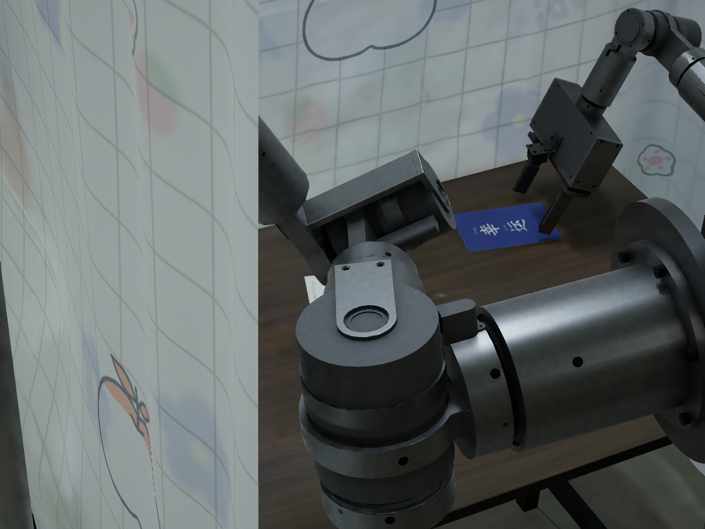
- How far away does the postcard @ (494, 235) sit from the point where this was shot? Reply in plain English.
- Roughly 221 centimeters.
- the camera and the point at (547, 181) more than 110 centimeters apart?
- Yes.
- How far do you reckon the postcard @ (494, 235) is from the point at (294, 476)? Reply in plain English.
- It's about 57 centimeters.
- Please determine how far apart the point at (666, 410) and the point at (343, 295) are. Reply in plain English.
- Just about 28 centimeters.
